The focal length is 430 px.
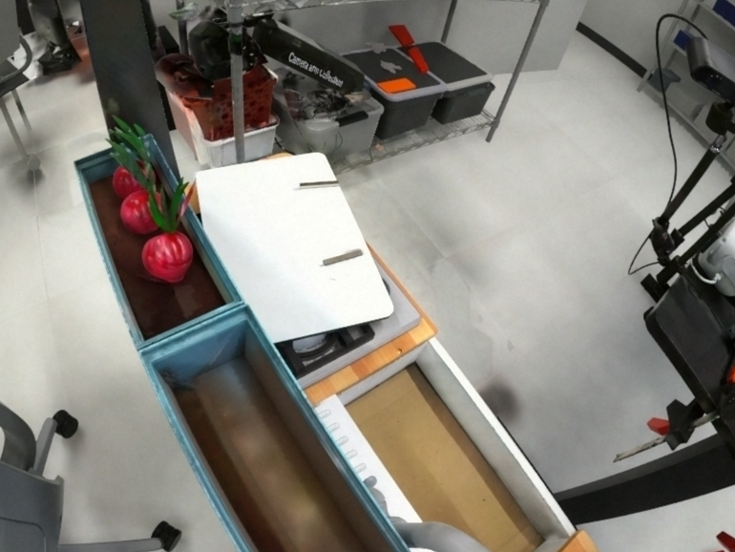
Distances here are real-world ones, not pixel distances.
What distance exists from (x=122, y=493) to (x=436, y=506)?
2.502 feet

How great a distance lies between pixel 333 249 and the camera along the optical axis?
1.785 ft

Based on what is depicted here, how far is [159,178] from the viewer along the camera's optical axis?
44.4 centimetres

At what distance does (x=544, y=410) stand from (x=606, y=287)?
0.611 meters

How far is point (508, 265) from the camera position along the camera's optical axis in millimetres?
1435

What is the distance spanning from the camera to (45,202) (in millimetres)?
1242

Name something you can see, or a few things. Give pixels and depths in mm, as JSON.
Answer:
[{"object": "radish", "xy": [173, 258], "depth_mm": 354}, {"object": "teal planter box", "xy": [258, 478], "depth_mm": 320}]

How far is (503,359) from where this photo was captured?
1.220 meters

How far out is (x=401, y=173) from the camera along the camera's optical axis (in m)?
1.600

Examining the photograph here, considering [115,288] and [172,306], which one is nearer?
[115,288]

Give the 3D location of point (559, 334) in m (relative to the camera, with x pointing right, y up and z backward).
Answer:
(0.630, -0.185, -1.310)

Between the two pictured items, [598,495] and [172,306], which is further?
[598,495]

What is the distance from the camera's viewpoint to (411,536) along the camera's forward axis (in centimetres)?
26.7

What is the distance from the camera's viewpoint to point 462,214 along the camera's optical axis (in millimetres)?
1532

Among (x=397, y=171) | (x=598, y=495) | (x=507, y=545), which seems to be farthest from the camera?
(x=397, y=171)

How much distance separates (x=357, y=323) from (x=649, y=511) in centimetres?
122.9

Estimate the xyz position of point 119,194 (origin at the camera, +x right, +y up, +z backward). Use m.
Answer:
(-0.263, 0.090, -0.404)

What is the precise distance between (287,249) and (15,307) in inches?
42.64
